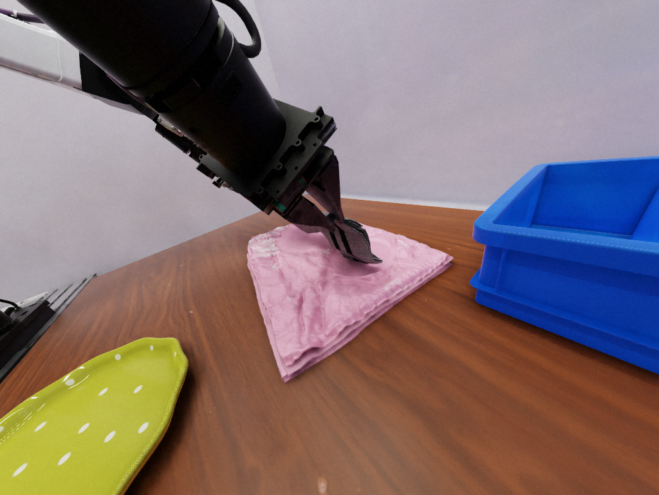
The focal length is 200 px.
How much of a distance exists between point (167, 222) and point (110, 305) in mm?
345

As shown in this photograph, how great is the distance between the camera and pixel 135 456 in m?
0.145

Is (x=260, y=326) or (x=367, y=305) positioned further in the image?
(x=260, y=326)

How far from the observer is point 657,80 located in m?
0.213

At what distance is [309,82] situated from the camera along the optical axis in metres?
0.605

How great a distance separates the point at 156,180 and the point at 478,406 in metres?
0.847

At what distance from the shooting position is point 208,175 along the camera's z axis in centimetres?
17.0

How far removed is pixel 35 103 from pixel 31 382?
24.30 inches

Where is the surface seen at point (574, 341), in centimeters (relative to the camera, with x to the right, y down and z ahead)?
(18.5, 7.1, 14.9)

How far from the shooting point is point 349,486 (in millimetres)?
114

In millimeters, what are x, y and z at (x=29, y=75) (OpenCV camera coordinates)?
(-379, -217, 249)

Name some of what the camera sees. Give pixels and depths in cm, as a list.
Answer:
- pink folded towel (309, 298): 23.9 cm

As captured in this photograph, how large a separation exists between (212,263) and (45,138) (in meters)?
0.517

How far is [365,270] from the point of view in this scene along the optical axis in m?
0.273

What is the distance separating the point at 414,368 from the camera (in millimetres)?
159

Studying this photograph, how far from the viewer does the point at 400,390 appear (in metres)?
0.148

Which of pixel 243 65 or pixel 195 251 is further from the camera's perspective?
pixel 195 251

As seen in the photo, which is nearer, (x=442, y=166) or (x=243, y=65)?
(x=243, y=65)
